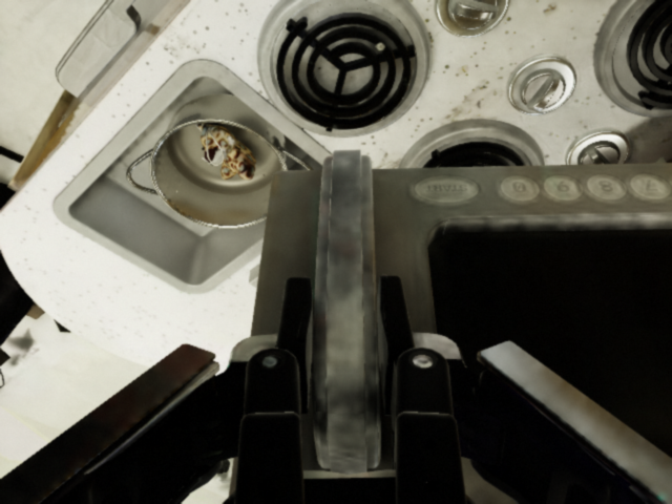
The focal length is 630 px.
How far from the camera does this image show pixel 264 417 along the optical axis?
0.403ft

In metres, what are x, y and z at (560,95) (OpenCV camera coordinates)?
(0.179, -0.125, 0.502)

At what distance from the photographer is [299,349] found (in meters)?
0.154

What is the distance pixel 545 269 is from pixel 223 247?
0.504 m

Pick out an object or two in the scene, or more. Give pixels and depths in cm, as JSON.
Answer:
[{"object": "stove knob", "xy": [539, 96], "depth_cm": 49.7}]

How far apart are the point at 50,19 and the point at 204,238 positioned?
61.3 cm

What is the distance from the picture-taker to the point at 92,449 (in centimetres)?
11.6

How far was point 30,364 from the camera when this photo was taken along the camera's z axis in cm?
185.1

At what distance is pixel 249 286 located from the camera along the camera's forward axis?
0.696 meters

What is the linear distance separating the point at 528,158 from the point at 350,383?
0.442 meters

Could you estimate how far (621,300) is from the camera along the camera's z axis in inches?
8.50

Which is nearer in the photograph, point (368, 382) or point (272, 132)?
point (368, 382)

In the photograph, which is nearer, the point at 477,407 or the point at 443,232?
the point at 477,407

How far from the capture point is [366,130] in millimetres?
530

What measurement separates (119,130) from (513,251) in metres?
0.417

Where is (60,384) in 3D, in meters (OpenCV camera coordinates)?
(-0.843, 0.406, 1.929)

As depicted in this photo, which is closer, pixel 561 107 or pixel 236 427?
pixel 236 427

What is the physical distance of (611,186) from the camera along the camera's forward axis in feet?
0.799
